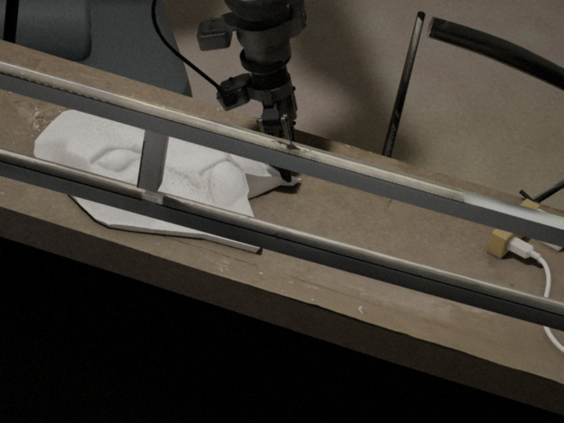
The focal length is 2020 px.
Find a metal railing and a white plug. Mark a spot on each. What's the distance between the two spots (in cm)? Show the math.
Metal railing: pixel (137, 201), depth ≈ 255.6 cm
White plug: pixel (519, 247), depth ≈ 276.8 cm
Difference in the image plane ≈ 51.1 cm
Depth difference = 276.8 - 255.6 = 21.2 cm
Straight-line distance = √(difference in the image plane² + depth difference²) = √(51.1² + 21.2²) = 55.3 cm
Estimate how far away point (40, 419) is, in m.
2.95
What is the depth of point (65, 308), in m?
2.82
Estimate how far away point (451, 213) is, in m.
2.44
